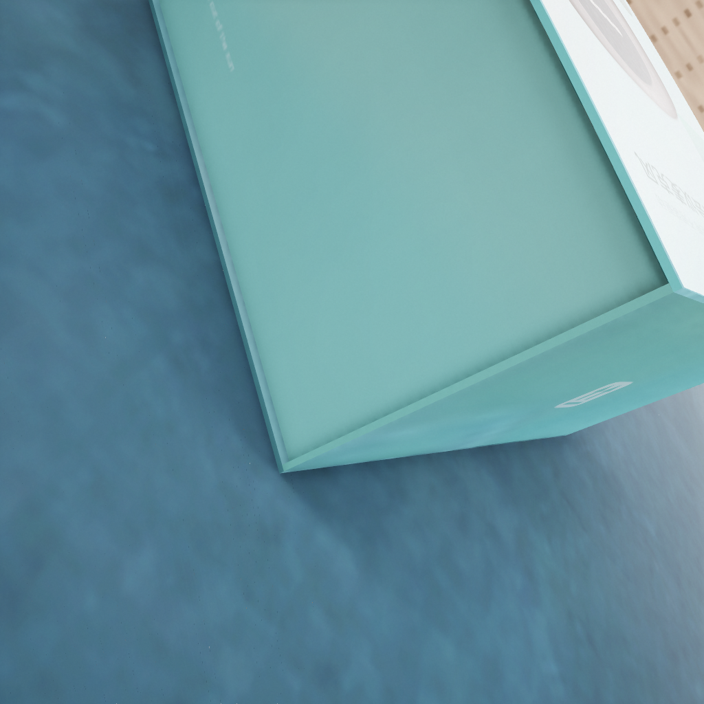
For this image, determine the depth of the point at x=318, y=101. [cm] 16.2
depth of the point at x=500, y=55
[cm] 13.0
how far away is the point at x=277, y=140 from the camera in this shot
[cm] 17.1
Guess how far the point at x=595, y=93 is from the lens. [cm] 12.0
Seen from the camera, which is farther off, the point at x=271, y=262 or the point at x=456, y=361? point at x=271, y=262
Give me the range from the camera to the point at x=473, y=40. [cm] 13.4
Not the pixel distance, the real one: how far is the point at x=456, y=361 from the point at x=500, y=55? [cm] 6.1
